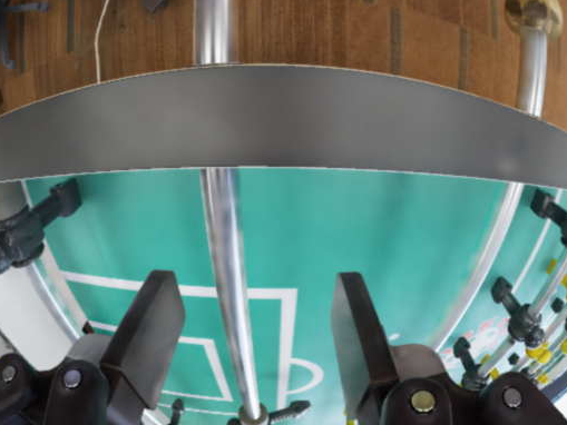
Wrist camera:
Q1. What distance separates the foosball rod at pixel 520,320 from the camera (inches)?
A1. 7.2 inches

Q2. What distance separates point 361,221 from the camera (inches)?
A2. 7.9 inches

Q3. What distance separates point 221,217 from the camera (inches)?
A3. 3.9 inches

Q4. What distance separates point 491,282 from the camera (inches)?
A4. 10.0 inches

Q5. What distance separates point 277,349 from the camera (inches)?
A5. 11.1 inches

